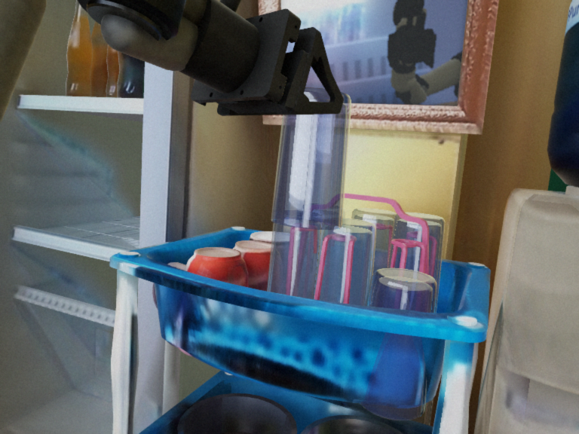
Q: From where the camera stands, is the point at (179, 387) or the clear glass at (314, 151) closer?
A: clear glass at (314, 151)
Q: Estimate depth: the pink holder at (425, 227). Measure in cm. A rough figure will do. Leave out the unit.
A: 52
Q: How far is the point at (482, 49) from me, looking through this camera in cm? A rough figure will do. Leave out the unit.
A: 62
Q: For this image, determine the depth of the point at (215, 78). Measure in cm. A rough figure will do. Leave out the unit.
A: 32
Q: please estimate depth for the point at (181, 132)
Measure in cm. A rough figure will do. Leave out the unit.
A: 67
Q: Guess how far the point at (151, 126) is from the lens. Measure in cm. A rough figure will do. Leave out the unit.
A: 67
Q: Tell me how far into the scene the point at (173, 359) sits, measured from the camera. Measure in cm. A rough figure will do. Leave out the unit.
A: 73
